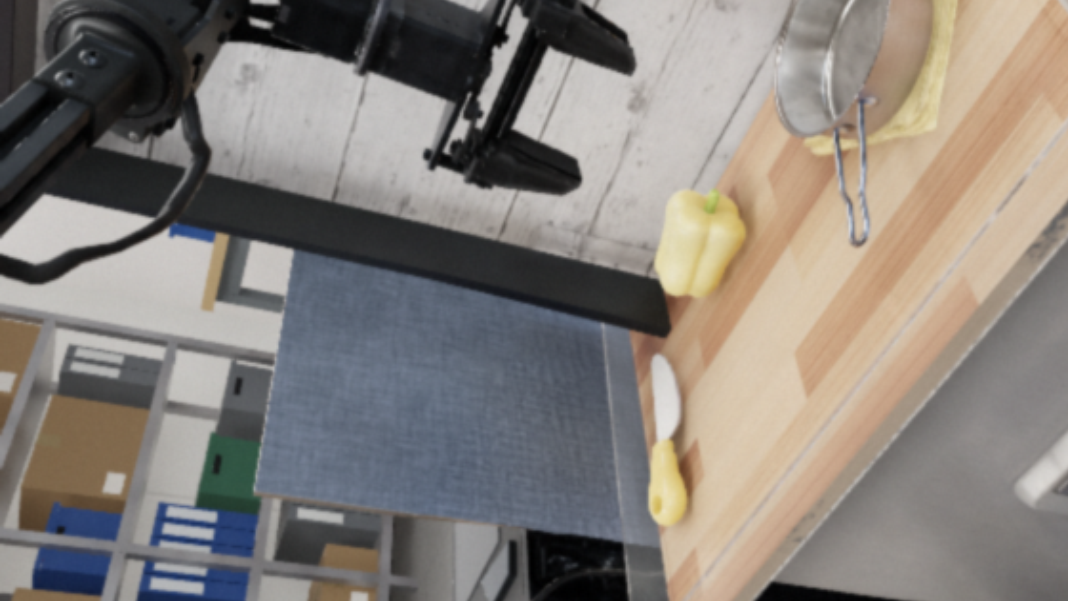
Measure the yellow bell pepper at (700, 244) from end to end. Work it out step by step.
Real size ≈ 6.5 cm
Opposite edges: (690, 293), (712, 189)
Apparent size = √((712 − 690)² + (293 − 189)²) = 106 px
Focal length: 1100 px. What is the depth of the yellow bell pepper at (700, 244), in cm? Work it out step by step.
Distance = focal length × real size / apparent size = 1100 × 6.5 / 106 = 67.5 cm
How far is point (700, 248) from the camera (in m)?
0.631
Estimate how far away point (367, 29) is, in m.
0.447
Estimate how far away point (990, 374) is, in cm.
49.6
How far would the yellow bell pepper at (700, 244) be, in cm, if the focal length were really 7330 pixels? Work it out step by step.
Distance = focal length × real size / apparent size = 7330 × 6.5 / 106 = 449.5 cm
